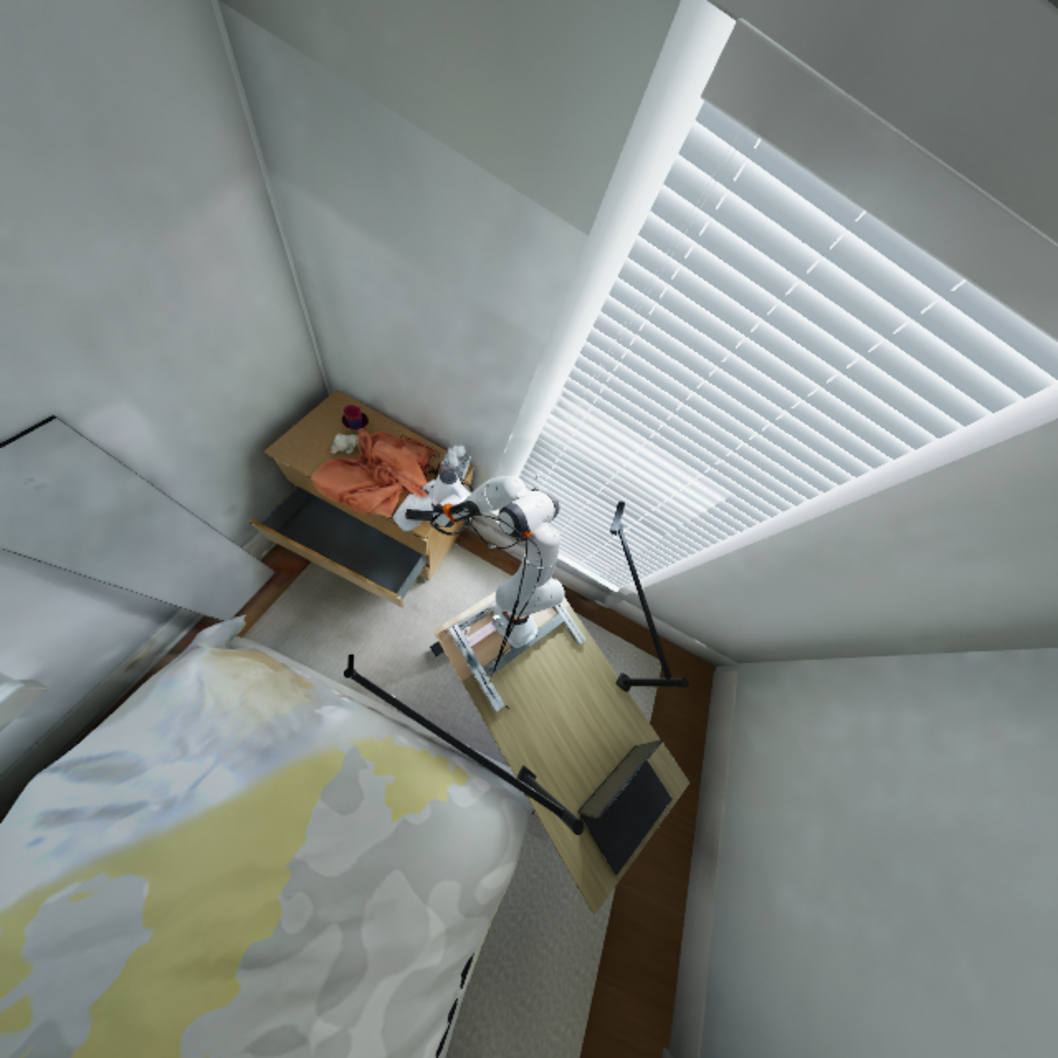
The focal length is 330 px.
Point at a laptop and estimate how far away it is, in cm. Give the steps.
Position in the image: (622, 800)
Endpoints: (605, 778), (656, 822)
Size in the image = sqrt((656 - 605)^2 + (822 - 778)^2) = 67 px
Physical size ≈ 28.6 cm
Distance from the camera = focal length * physical size / size in the image = 330 * 28.6 / 67 = 140.9 cm
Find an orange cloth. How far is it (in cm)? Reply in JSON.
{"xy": [346, 485], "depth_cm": 148.5}
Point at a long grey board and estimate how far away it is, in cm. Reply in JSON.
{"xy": [86, 513], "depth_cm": 101.8}
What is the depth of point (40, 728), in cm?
130.1
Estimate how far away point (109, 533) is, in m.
1.10
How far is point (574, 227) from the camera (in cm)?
81.1
